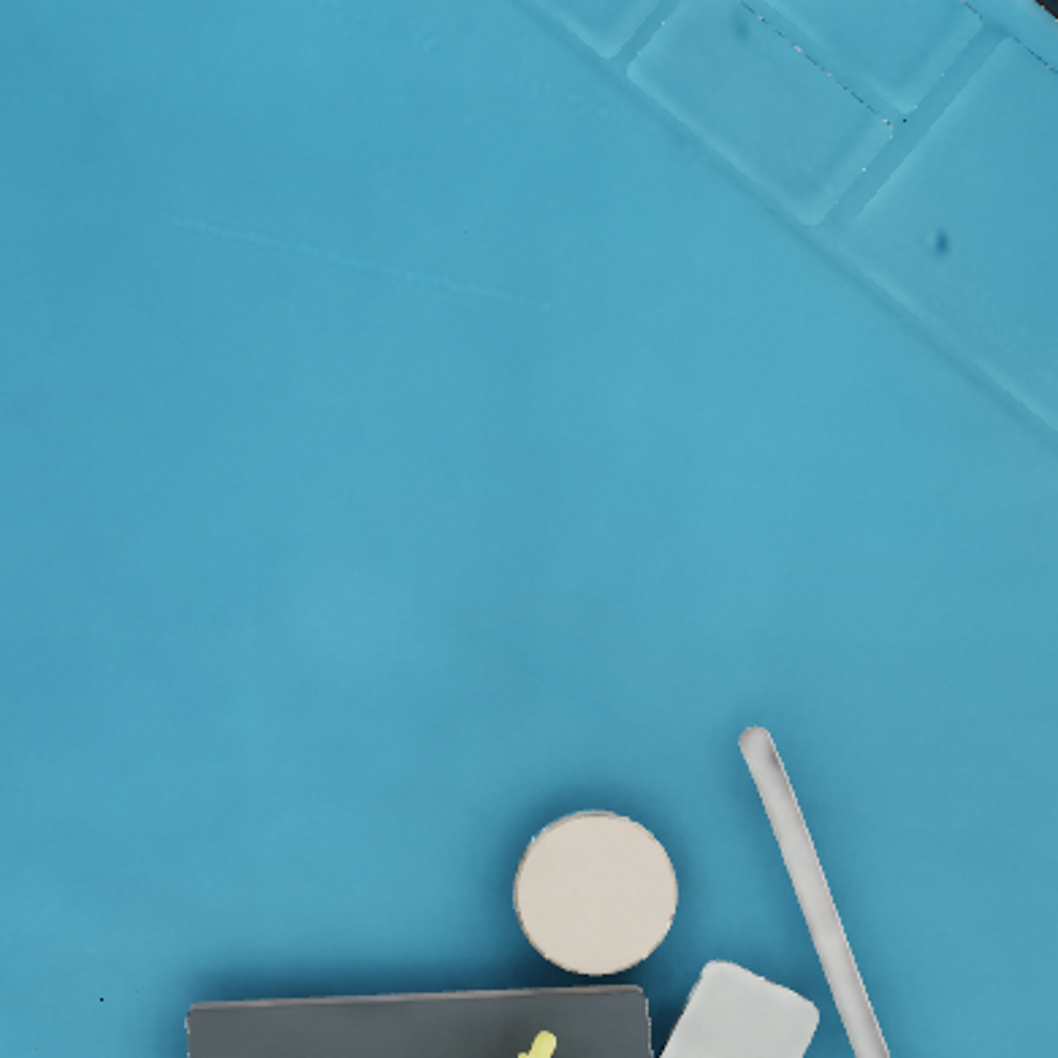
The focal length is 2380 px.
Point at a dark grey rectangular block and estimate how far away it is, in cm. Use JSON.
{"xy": [291, 1029], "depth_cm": 25.4}
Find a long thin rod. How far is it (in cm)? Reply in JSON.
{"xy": [771, 779], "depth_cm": 25.4}
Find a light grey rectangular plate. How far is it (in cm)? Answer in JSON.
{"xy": [760, 1026], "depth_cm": 25.5}
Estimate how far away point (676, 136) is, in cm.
25.5
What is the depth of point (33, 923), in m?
0.259
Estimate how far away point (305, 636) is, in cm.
25.8
